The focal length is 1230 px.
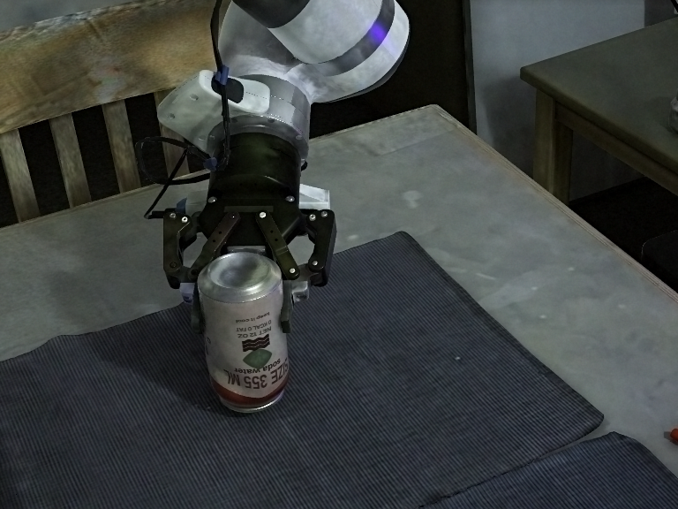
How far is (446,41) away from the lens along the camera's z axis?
237.8 cm

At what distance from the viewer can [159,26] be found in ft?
4.572

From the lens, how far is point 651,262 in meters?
1.196

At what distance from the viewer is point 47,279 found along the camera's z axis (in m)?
1.184

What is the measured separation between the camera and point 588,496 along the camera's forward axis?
35.78 inches

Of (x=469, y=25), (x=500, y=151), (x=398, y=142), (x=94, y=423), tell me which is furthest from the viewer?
(x=500, y=151)

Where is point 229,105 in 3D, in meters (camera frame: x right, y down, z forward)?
(-0.090, -0.122, 1.005)

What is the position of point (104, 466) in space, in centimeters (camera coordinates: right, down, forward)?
(-18.4, 16.6, 96.3)

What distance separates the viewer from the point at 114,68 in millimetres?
1387

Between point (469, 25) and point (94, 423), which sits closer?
point (94, 423)

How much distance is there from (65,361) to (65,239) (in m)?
0.211

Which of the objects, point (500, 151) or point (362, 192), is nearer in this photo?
point (362, 192)

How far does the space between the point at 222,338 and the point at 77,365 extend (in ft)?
0.612

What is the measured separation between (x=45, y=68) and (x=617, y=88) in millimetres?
1134

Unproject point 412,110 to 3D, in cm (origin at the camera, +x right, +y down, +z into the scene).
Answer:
(8.6, -16.7, 143.1)

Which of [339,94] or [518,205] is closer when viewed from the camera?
[339,94]

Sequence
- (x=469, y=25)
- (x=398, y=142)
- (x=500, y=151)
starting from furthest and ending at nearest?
1. (x=500, y=151)
2. (x=469, y=25)
3. (x=398, y=142)

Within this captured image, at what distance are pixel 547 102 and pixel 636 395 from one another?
4.245 ft

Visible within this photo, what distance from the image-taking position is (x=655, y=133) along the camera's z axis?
6.570 ft

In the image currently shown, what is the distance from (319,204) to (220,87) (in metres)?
0.152

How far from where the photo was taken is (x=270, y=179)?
99.5cm

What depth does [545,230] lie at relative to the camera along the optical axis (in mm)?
1210

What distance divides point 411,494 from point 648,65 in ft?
4.846
